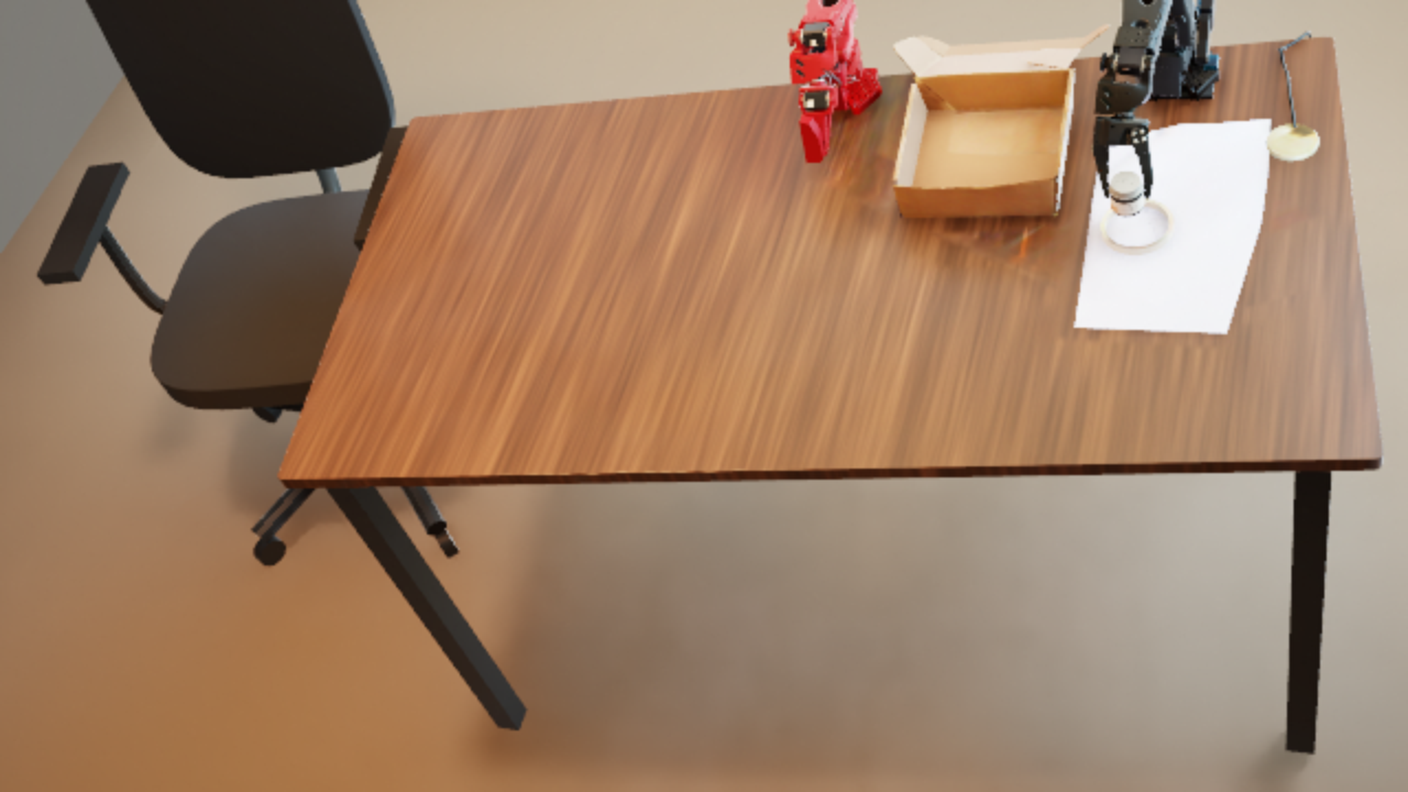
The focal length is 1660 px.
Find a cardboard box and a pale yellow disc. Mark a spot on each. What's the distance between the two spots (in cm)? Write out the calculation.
Cardboard box: at (995, 137), depth ~ 231.4 cm
Pale yellow disc: at (1288, 137), depth ~ 217.3 cm
Difference across the image ~ 35.9 cm
Depth difference = 231.4 - 217.3 = 14.1 cm
Distance = sqrt(difference across the image**2 + depth difference**2) = sqrt(35.9**2 + 14.1**2) = 38.6 cm
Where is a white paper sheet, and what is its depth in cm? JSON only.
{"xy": [1200, 201], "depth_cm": 214.7}
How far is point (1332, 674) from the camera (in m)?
2.498
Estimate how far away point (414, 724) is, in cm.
285.4
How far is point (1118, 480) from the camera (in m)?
2.808
